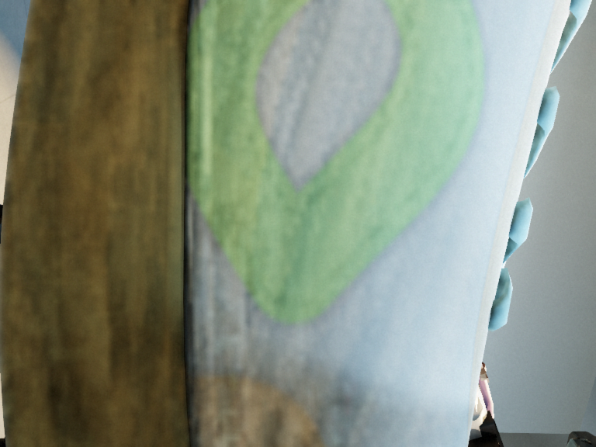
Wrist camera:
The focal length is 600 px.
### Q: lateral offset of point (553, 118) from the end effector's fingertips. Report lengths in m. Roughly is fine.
About 0.04 m right, I think.

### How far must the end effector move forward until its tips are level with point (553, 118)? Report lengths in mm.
13 mm in the pointing direction.

